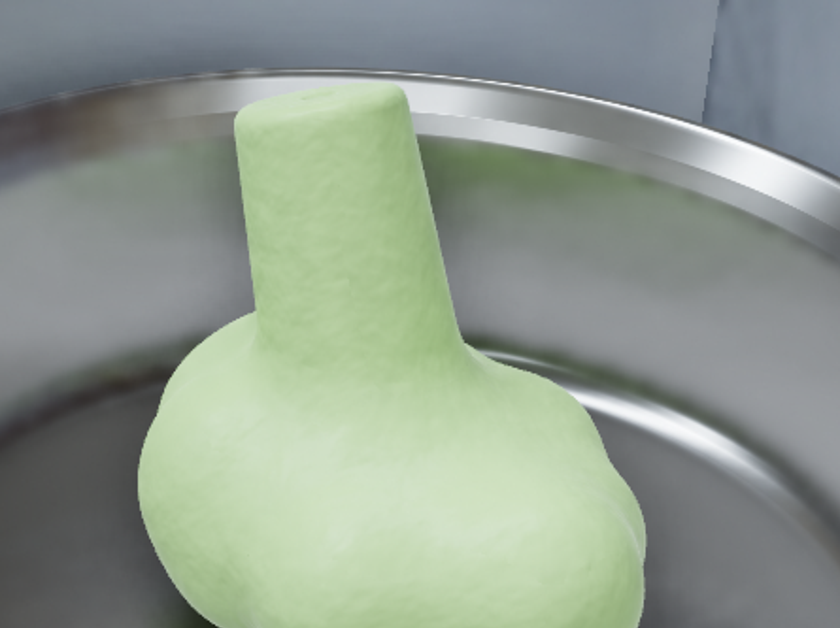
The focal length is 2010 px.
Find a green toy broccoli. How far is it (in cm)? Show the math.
Pixel: (406, 476)
Edges: (152, 546), (486, 356)
Size in pixels = sqrt((486 - 152)^2 + (546 - 356)^2) = 384 px
Real size: about 2.8 cm
Depth = focal length * real size / size in pixels = 2010 * 2.8 / 384 = 14.7 cm
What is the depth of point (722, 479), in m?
0.18
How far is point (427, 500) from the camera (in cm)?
13.6
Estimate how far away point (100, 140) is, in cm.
17.2
